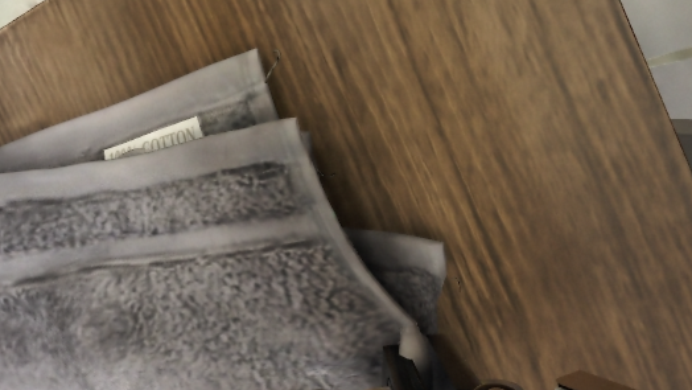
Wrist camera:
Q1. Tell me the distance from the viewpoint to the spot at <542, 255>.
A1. 161 mm

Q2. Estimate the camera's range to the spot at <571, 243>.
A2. 158 mm

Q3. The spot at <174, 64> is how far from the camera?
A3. 176 mm

